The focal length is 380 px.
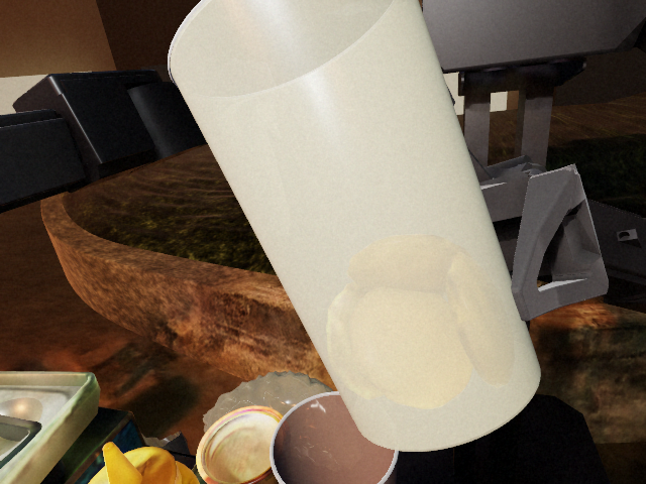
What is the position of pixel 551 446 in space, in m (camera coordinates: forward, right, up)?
(1.058, 0.643, -0.575)

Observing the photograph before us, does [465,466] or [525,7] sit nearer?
[525,7]

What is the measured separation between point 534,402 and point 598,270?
1.252m

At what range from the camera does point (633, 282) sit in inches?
13.19

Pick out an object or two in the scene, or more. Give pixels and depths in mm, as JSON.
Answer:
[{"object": "white jug", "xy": [420, 287], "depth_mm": 127}]

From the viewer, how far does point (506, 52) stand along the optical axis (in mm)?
503

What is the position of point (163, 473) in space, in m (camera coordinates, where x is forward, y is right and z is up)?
(0.188, -0.080, -0.115)

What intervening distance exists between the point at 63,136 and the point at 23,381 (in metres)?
0.225

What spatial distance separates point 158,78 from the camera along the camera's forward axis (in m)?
0.476

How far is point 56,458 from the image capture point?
0.880 feet

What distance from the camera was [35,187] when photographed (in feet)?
1.132

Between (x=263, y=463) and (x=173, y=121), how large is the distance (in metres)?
0.396

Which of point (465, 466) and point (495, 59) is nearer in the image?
point (495, 59)

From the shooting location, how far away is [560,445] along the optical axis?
1.058m

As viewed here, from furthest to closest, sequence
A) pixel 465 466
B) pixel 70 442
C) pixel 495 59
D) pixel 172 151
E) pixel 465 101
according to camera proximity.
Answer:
pixel 465 466
pixel 465 101
pixel 495 59
pixel 172 151
pixel 70 442

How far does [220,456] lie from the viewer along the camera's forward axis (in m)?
0.312

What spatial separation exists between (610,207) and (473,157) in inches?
8.79

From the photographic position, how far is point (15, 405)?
0.982ft
